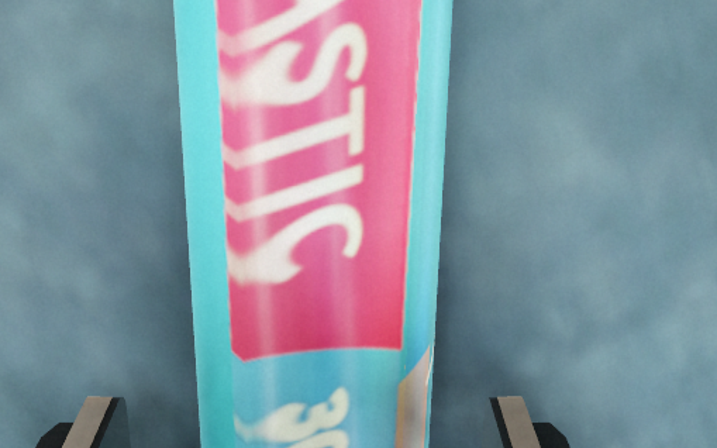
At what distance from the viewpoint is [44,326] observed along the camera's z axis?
200 millimetres

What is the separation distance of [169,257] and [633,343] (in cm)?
10.4

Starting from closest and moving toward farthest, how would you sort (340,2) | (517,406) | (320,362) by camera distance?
(340,2)
(320,362)
(517,406)

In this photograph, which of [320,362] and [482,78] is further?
[482,78]

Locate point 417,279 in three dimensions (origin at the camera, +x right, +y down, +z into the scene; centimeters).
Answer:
(1.0, 1.0, 15.6)

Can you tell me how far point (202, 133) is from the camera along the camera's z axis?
5.71 inches

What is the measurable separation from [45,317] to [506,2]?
118 mm

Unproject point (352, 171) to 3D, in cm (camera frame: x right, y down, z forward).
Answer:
(-0.1, -0.8, 14.1)

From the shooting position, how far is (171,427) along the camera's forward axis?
0.21 meters

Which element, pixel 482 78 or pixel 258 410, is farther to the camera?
pixel 482 78

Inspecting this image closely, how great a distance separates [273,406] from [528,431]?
0.05 metres

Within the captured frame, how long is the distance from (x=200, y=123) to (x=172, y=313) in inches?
2.63

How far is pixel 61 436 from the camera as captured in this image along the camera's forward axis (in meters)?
0.17

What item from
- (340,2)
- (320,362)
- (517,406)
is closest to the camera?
(340,2)

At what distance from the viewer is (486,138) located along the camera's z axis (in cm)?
18.5

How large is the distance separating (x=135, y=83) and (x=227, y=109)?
0.159ft

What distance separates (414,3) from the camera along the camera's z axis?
13.6cm

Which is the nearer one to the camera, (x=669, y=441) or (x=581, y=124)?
(x=581, y=124)

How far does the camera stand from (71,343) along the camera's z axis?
201 mm

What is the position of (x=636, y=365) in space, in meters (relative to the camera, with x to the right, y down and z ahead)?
(0.062, 0.032, 0.205)

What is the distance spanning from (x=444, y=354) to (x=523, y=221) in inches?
1.39

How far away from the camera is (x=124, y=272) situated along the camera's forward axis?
19.5 centimetres

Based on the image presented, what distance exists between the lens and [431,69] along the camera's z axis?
0.472 ft
